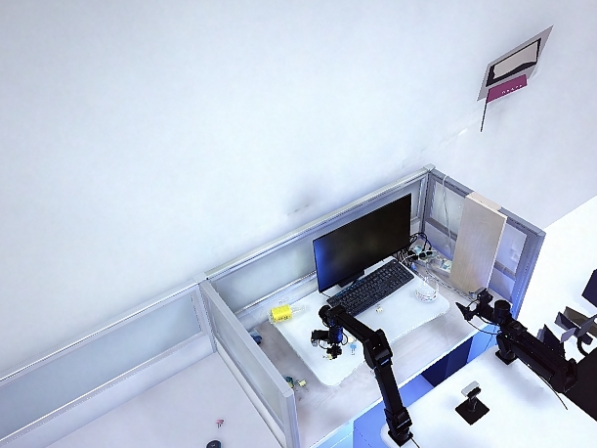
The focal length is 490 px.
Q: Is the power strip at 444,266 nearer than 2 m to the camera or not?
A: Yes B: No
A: B
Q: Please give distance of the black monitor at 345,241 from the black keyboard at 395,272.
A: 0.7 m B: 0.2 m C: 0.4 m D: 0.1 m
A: C
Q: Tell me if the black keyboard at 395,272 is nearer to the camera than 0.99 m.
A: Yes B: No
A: B
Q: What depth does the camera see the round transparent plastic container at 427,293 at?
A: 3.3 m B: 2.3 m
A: B
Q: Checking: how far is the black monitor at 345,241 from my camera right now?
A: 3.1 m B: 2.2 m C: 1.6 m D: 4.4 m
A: B
